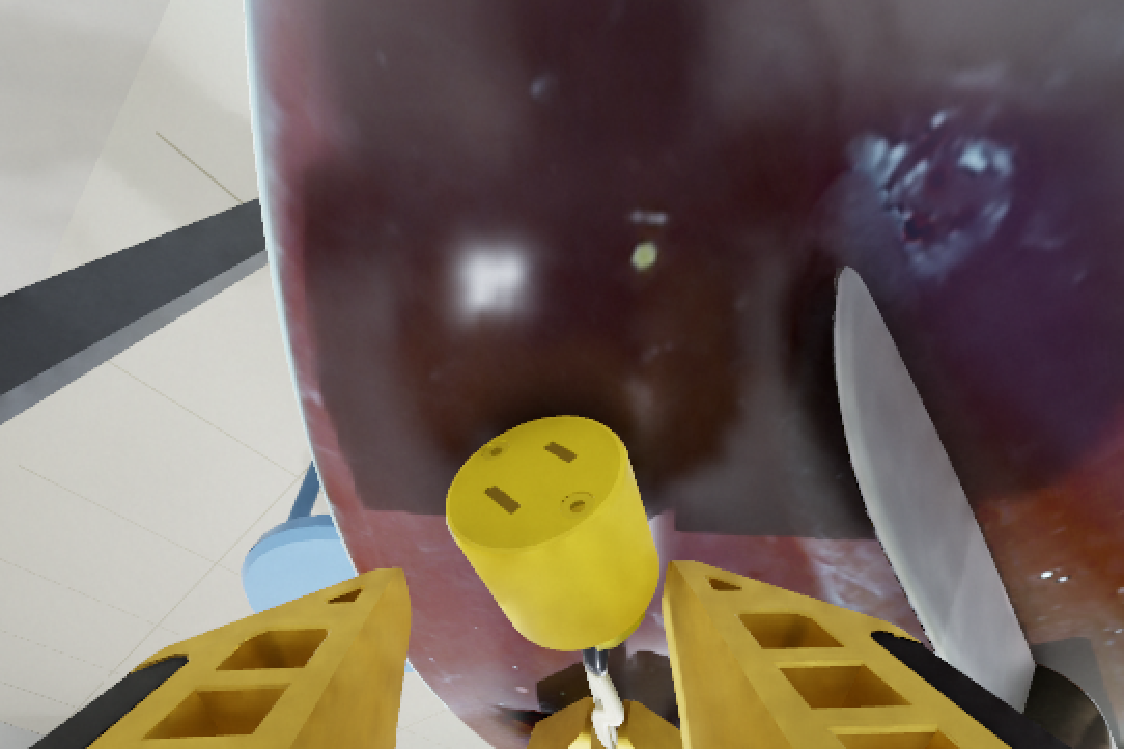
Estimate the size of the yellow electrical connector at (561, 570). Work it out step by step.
Physical size ~ 4.0 cm
Endpoints: (518, 425), (585, 649)
Size in the image = sqrt((585 - 518)**2 + (649 - 425)**2) = 234 px
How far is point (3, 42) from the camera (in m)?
0.401
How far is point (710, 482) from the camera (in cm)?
10.0
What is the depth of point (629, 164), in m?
0.066
